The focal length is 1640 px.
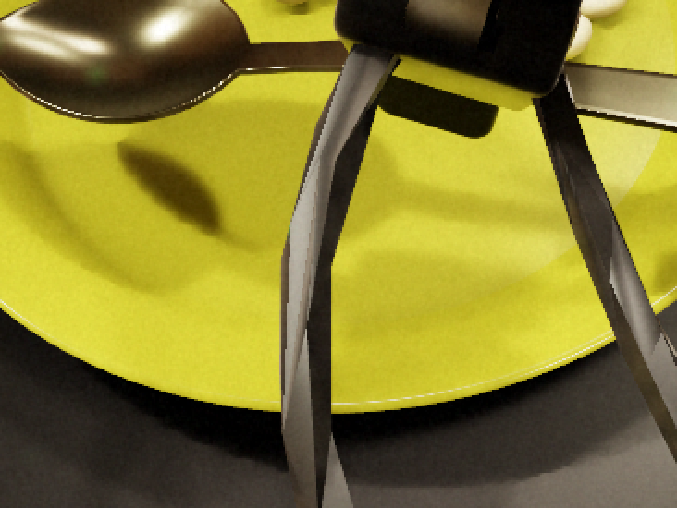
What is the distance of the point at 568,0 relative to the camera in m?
0.19

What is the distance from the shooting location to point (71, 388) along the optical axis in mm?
313

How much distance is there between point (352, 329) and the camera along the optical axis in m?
0.31

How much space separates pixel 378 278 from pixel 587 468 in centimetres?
5.5

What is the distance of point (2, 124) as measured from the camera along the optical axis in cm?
34.1

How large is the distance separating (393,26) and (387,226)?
0.14 meters

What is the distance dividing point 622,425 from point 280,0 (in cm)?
12.1

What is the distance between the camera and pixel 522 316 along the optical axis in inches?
11.78

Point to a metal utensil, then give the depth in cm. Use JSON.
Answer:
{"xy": [117, 47], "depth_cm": 32.3}

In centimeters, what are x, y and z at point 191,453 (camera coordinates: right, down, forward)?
(-2.7, 3.7, 30.3)

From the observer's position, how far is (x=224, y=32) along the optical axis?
31.4 centimetres

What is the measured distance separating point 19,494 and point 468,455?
0.271 feet

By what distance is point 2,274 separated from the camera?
30.7 cm

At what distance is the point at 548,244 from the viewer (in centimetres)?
31.9

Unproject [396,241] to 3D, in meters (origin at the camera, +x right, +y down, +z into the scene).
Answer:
(0.011, -0.003, 0.322)
